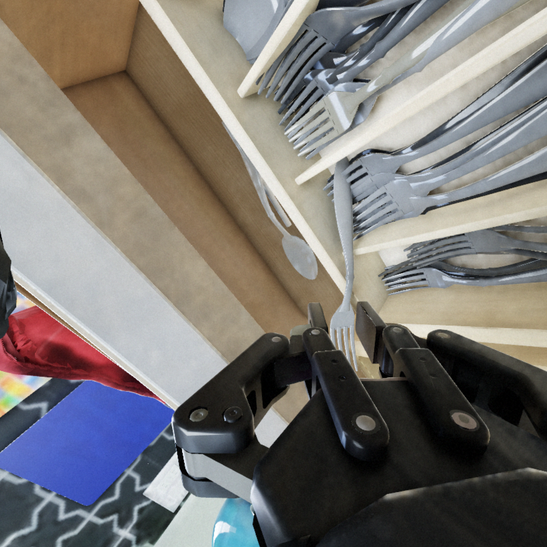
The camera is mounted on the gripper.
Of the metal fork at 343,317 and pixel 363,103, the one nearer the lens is pixel 363,103.
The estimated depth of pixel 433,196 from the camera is 15.6 centimeters.
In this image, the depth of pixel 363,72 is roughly 15.8 centimeters.
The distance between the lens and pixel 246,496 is 6.8 centimeters.
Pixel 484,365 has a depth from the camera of 9.5 centimeters.
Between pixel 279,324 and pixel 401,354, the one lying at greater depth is pixel 279,324.
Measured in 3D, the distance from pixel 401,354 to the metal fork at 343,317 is 12.1 centimeters.
